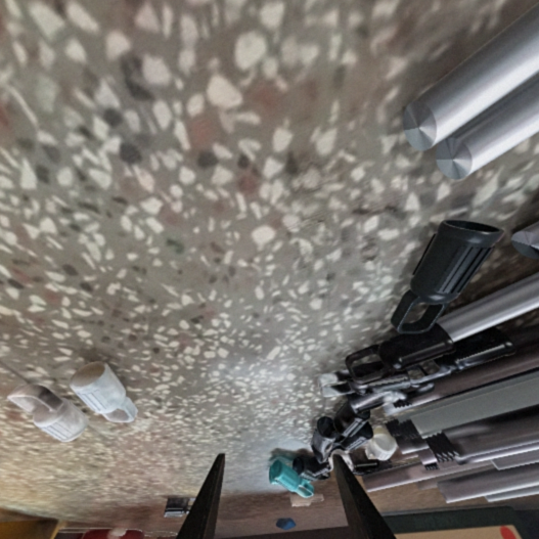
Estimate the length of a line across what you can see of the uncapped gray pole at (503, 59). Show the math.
Real size ≈ 2.1 cm
Opposite edges: (489, 41), (523, 83)
Size in the image = sqrt((523 - 489)^2 + (83 - 41)^2) = 54 px
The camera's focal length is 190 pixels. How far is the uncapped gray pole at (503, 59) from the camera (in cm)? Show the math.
Distance = focal length * real size / size in the image = 190 * 2.1 / 54 = 7.4 cm
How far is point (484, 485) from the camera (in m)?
0.25
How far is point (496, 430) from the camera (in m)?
0.16
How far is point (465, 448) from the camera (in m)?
0.16
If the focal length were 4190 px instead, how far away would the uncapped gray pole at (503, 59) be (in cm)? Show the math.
Distance = focal length * real size / size in the image = 4190 * 2.1 / 54 = 162.9 cm
